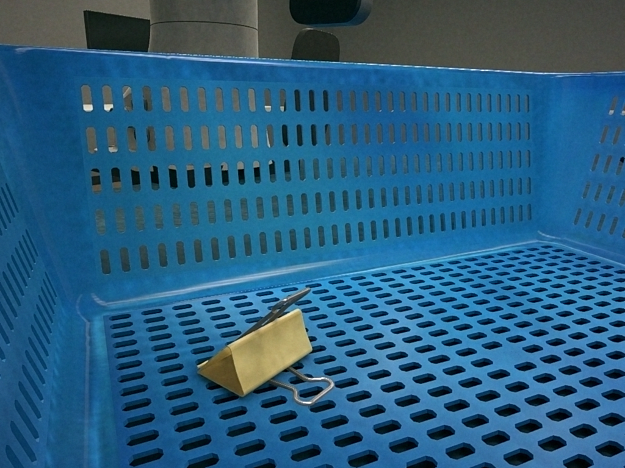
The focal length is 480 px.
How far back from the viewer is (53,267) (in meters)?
0.180

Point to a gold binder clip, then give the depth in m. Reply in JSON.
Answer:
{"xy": [257, 367], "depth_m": 0.142}

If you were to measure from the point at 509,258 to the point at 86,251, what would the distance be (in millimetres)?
213

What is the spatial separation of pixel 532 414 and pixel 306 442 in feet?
0.212

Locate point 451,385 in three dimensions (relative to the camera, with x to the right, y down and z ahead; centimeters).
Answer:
(4.3, 4.7, 14.7)

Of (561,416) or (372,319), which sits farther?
(372,319)

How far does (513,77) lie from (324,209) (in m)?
0.146

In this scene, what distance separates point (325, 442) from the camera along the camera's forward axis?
121 millimetres

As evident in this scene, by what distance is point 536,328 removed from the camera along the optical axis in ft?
0.605

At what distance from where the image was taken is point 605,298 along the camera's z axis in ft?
0.697

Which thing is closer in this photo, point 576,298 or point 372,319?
point 372,319

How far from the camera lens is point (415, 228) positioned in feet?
0.851

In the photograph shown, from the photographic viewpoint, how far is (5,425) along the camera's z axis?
0.090 meters

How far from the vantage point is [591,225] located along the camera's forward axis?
279mm

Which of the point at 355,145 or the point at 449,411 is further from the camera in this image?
the point at 355,145

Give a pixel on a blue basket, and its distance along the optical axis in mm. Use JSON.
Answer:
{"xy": [82, 387], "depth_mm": 140}

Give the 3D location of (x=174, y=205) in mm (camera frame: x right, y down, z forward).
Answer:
(-111, -23, 386)

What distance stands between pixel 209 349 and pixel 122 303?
0.049 m

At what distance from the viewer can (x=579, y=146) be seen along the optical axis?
0.947 ft
